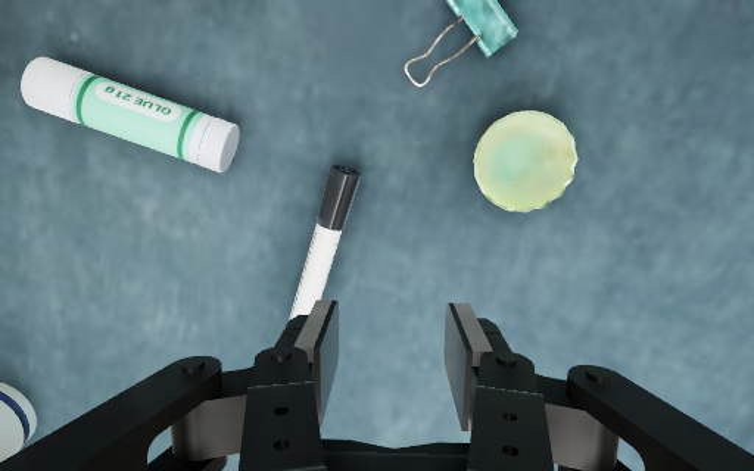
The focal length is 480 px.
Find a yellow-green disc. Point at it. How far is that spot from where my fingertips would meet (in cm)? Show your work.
Where the fingertips would meet: pixel (391, 337), depth ≈ 15.1 cm
Yellow-green disc: pixel (541, 162), depth ≈ 24.4 cm
Forward = object depth − fingertip depth = 24.4 − 15.1 = 9.3 cm
Right of the fingertips ≈ 7.8 cm
Down from the fingertips ≈ -6.9 cm
Total distance = √(forward² + right² + down²) = √(9.3² + 7.8² + (-6.9)²) = 14.0 cm
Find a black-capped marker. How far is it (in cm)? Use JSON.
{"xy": [320, 250], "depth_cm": 25.4}
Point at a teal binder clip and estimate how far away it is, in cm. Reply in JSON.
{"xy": [495, 21], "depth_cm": 21.9}
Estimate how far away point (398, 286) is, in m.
0.28
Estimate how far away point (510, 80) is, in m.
0.24
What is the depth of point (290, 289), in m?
0.28
